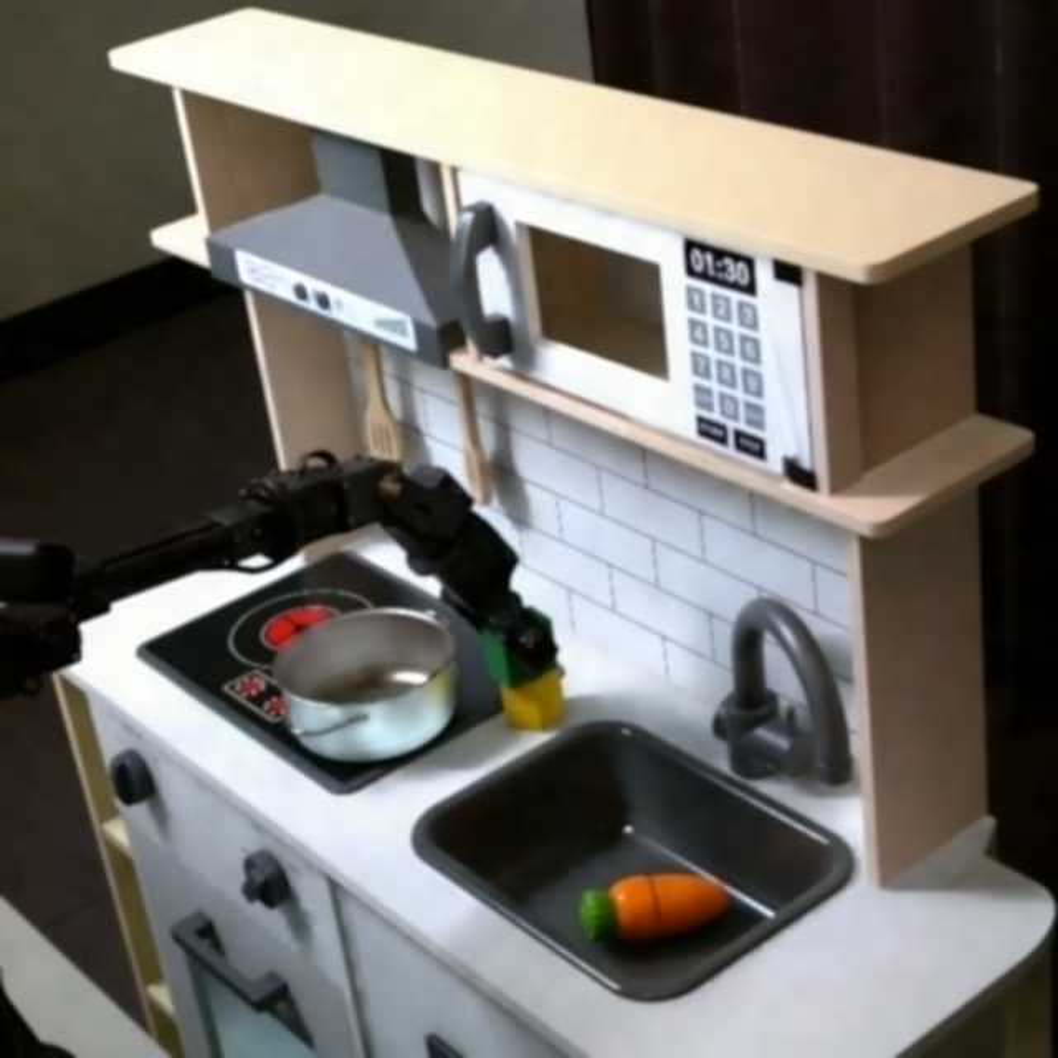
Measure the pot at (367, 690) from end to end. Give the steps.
Actual size ≈ 11.5 cm
Edges: (277, 684), (454, 684)
Size in the image = 454 - 277 = 177 px
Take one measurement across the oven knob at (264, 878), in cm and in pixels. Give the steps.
Actual size ≈ 2.7 cm
Edges: (246, 878), (289, 878)
Size in the image = 289 - 246 = 43 px
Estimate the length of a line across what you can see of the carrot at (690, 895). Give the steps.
Actual size ≈ 3.0 cm
Edges: (687, 876), (695, 927)
Size in the image = sqrt((695 - 687)^2 + (927 - 876)^2) = 52 px
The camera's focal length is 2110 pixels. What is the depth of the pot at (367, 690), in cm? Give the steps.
Depth = focal length * actual size / size in the image = 2110 * 11.5 / 177 = 137.1 cm
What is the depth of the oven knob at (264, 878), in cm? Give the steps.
Depth = focal length * actual size / size in the image = 2110 * 2.7 / 43 = 132.5 cm
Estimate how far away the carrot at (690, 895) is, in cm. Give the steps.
Depth = focal length * actual size / size in the image = 2110 * 3.0 / 52 = 121.7 cm
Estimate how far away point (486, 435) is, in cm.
147.6
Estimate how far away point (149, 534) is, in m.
2.933
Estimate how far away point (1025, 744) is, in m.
2.232
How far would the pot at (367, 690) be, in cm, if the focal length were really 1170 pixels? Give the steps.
Depth = focal length * actual size / size in the image = 1170 * 11.5 / 177 = 76.0 cm
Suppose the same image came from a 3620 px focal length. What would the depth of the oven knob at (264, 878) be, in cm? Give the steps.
Depth = focal length * actual size / size in the image = 3620 * 2.7 / 43 = 227.3 cm
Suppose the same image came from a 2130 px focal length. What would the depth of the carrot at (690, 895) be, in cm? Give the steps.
Depth = focal length * actual size / size in the image = 2130 * 3.0 / 52 = 122.9 cm
